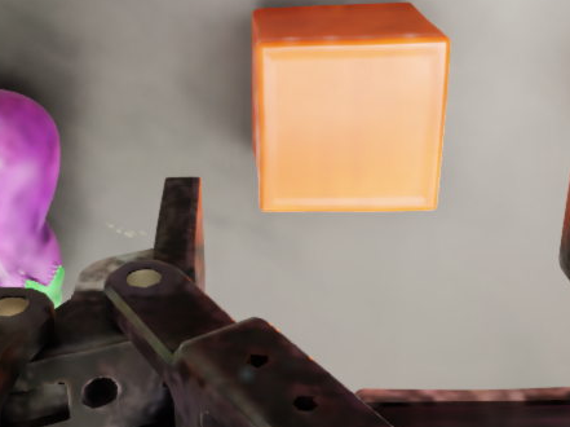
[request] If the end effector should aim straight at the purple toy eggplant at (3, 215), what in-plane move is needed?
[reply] Roughly 9.3 cm to the left and 3.3 cm down.
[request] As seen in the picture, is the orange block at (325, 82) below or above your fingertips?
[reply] The orange block at (325, 82) appears above the fingertips in the picture.
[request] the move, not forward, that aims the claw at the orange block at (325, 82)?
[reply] That's 0.6 cm to the left and 1.1 cm up.
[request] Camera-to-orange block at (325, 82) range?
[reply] It's roughly 21.1 cm from the lens.
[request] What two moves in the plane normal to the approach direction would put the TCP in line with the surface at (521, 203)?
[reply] 6.5 cm to the right and 4.3 cm down to line up with the surface at (521, 203).
